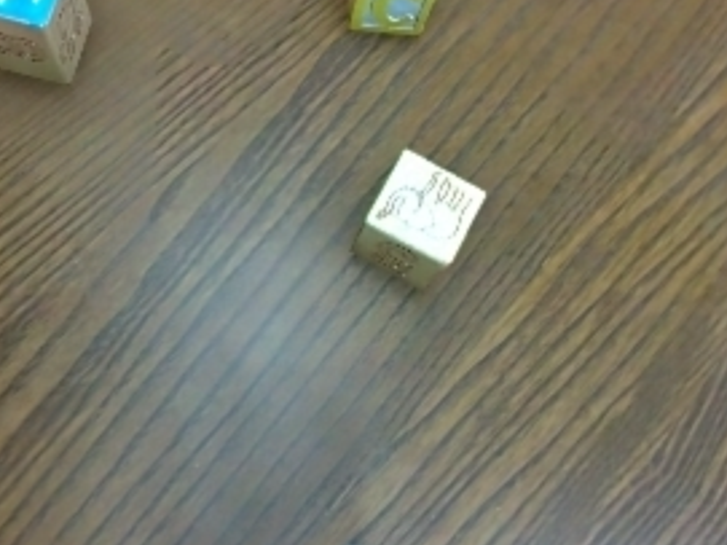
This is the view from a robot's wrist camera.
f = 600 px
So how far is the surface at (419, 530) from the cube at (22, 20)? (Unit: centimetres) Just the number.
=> 21
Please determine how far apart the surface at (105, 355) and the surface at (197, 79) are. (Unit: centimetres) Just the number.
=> 11
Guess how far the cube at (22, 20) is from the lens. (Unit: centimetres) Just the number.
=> 19
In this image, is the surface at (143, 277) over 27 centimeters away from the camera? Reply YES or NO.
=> NO
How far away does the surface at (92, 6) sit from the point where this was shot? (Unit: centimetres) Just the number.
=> 23
